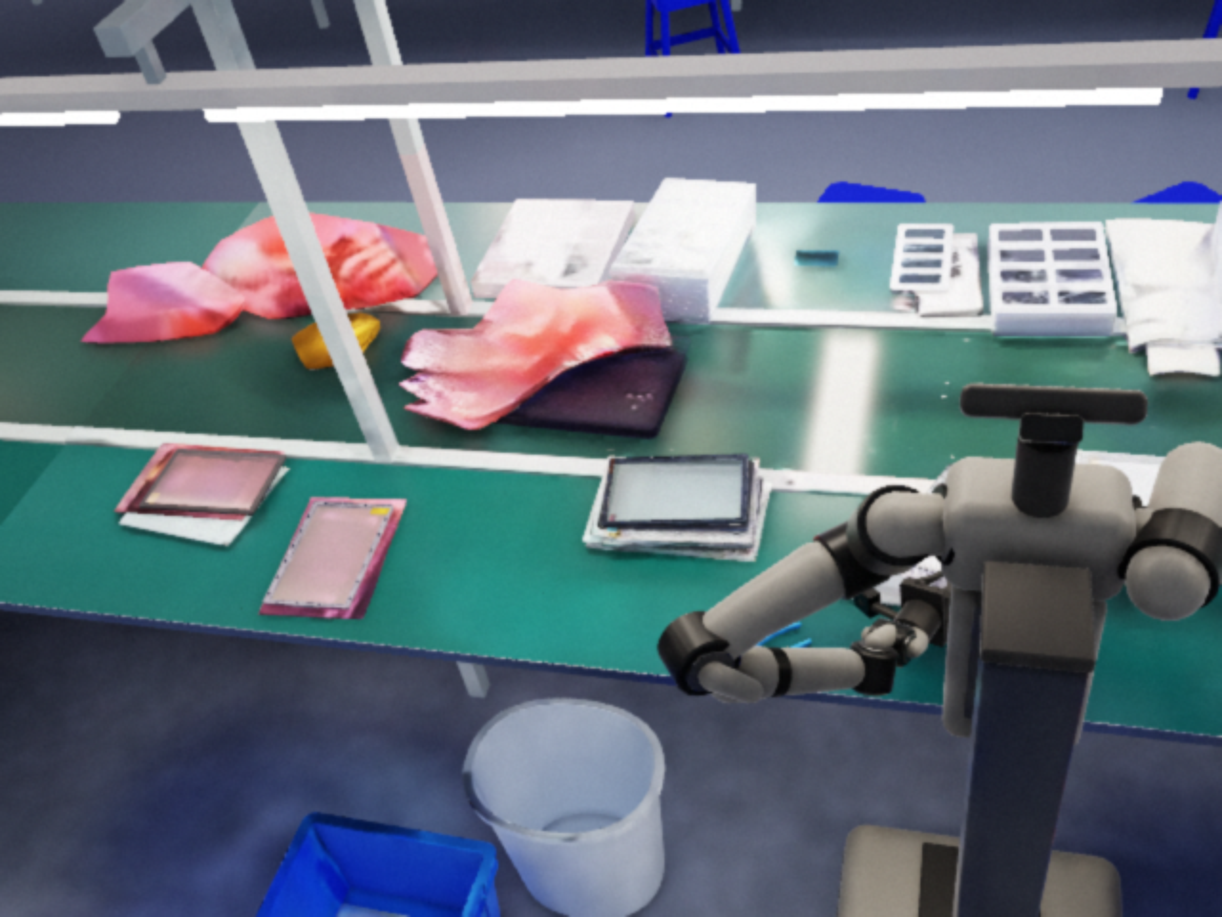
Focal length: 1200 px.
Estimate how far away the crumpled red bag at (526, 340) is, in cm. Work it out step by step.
Real span ≈ 53.5 cm
Edges: (409, 391), (652, 286)
Span in pixels = √((652 - 409)² + (391 - 286)²) = 265 px
Depth = focal length × real span / span in pixels = 1200 × 53.5 / 265 = 242.3 cm
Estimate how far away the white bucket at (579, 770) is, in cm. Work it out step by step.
Real span ≈ 34.6 cm
Edges: (472, 807), (660, 807)
Span in pixels = 660 - 472 = 188 px
Depth = focal length × real span / span in pixels = 1200 × 34.6 / 188 = 220.9 cm
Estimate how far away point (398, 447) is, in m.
2.312
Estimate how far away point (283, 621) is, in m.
2.046
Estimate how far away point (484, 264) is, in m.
2.683
